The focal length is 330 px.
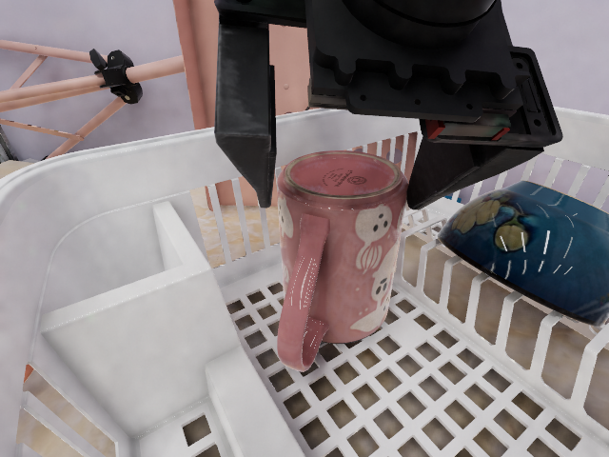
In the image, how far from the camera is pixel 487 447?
0.197 metres

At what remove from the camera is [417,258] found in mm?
352

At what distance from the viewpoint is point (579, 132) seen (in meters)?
0.275

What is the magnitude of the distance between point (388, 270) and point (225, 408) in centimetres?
13.0

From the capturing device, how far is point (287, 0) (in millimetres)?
136

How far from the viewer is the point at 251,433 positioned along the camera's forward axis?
0.167m

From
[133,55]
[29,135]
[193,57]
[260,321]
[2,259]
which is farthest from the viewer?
[29,135]

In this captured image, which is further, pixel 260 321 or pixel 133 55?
pixel 133 55

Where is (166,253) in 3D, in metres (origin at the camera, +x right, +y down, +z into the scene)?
(-0.100, 0.018, 0.234)

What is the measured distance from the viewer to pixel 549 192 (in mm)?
223

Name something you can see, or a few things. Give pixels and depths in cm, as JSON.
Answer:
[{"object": "pink mug", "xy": [351, 202], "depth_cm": 18.3}, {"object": "white dish rack", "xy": [93, 255], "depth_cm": 22.3}, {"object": "dark blue bowl", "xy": [513, 226], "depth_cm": 21.6}, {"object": "pink perforated board", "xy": [198, 30], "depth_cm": 35.7}]

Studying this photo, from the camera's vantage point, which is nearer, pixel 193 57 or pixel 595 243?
pixel 595 243

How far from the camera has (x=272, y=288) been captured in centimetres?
31.7

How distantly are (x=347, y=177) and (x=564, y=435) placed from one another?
0.210 m

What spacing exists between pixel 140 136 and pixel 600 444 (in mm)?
643

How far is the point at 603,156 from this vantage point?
26.6cm

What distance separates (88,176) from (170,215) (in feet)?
0.182

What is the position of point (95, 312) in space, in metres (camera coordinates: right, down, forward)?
(-0.098, 0.040, 0.153)
